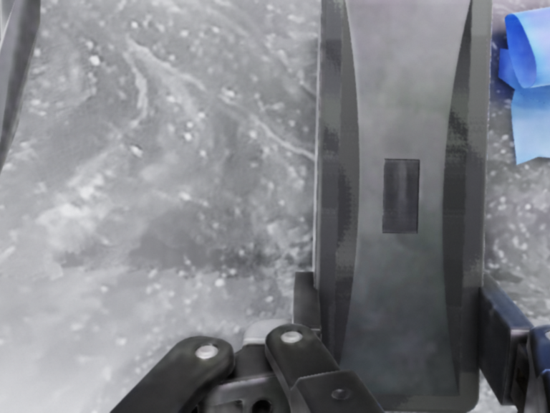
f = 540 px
Report the point-to-point distance between the point at (354, 409) and the point at (319, 290).
Options: 6 centimetres | 3 centimetres
=> 6 centimetres
How much is the distance from the point at (126, 241) to the point at (245, 366)?
Options: 14 centimetres | 9 centimetres
=> 9 centimetres
From the camera, how far is the point at (3, 117)?
Options: 61 centimetres | 31 centimetres | 15 centimetres | 8 centimetres
=> 8 centimetres
Can you tell how far the point at (245, 366) is from the camera?
Options: 12 centimetres | 25 centimetres
=> 12 centimetres
Which is closer to where the photo was taken from, the point at (63, 247) or the point at (319, 290)?
Options: the point at (63, 247) | the point at (319, 290)
=> the point at (319, 290)
distance camera the point at (126, 241)
Options: 19 centimetres | 87 centimetres | 41 centimetres
=> 19 centimetres
Guess how far the point at (224, 208) is from the lens.
Options: 13 centimetres | 19 centimetres
=> 19 centimetres
